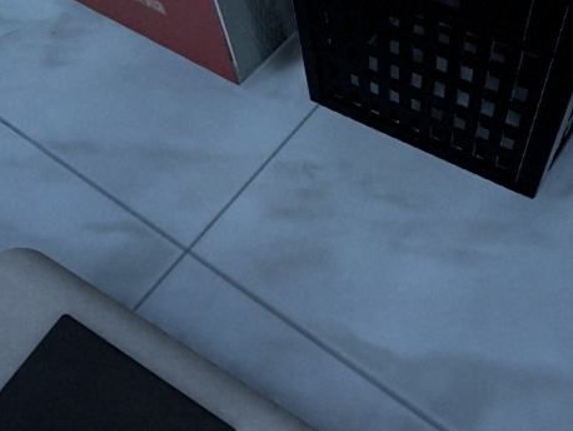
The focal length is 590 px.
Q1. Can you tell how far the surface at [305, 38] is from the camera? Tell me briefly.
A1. Close to 77.3 centimetres.

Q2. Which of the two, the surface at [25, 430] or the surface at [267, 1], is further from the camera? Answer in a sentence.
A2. I think the surface at [267, 1].

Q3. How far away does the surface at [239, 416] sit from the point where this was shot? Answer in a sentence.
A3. I'd say 46.8 centimetres.

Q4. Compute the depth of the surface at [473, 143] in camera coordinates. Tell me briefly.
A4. Roughly 73.8 centimetres.

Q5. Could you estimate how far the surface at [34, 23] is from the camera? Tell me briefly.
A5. Around 109.7 centimetres.

